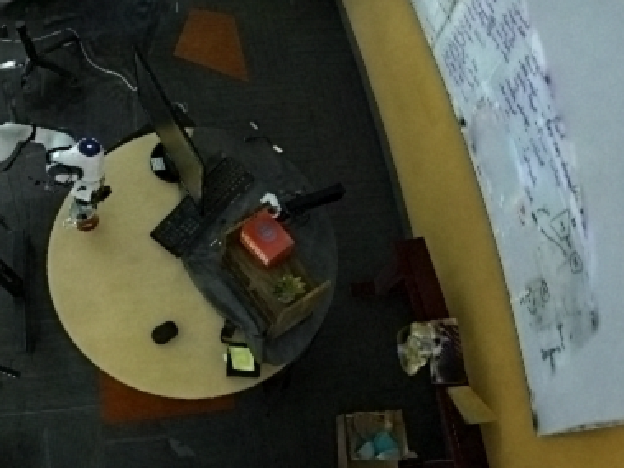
Given the wooden shelf stand at 239,257 and point 479,81, return the one farther from the camera.
1) the wooden shelf stand at 239,257
2) point 479,81
2

camera to point 554,276 longer than camera to point 364,154?
1) Yes
2) No
2

Point 178,262 — depth?
1) 1.4 feet
2) 0.6 feet
3) 3.0 feet
4) 6.5 feet
4

